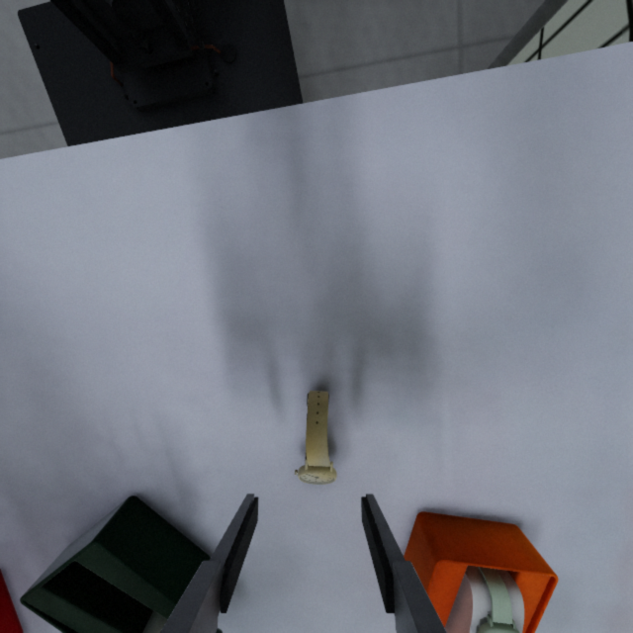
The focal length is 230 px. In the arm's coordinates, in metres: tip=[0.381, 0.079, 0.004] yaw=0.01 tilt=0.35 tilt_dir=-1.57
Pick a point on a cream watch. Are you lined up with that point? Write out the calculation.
Cream watch: pixel (317, 406)
Where the gripper would land: (311, 457)
Error right in the image ≈ 0.004 m
Error up in the image ≈ 0.036 m
Image right, in the arm's axes = (cos(yaw), sin(yaw)) = (cos(0.01), sin(0.01)) = (1.000, 0.010)
Image up, in the arm's axes = (-sin(yaw), cos(yaw)) = (-0.010, 1.000)
Move = error right × image right + error up × image up = 0.004 × (1.000, 0.010) + 0.036 × (-0.010, 1.000) = (0.004, 0.036) m
Target = tip + move = (0.381, 0.079) + (0.004, 0.036) = (0.385, 0.115) m
Length of the move = √(0.004² + 0.036²) = 0.036 m
Lined up (within 0.02 m)? 0.036 ≥ 0.02, so no
